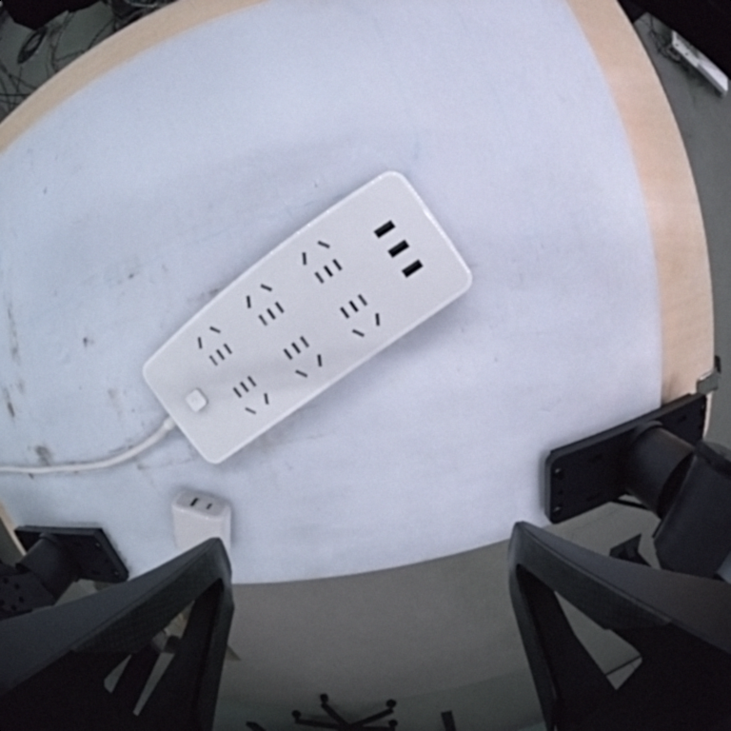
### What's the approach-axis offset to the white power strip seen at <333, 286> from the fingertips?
~13.5 centimeters

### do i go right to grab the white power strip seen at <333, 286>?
no

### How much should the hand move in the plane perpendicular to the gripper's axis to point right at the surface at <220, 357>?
left by 8.7 centimeters; up by 2.6 centimeters

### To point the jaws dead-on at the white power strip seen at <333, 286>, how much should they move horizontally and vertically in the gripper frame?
left by 1.5 centimeters; up by 6.7 centimeters

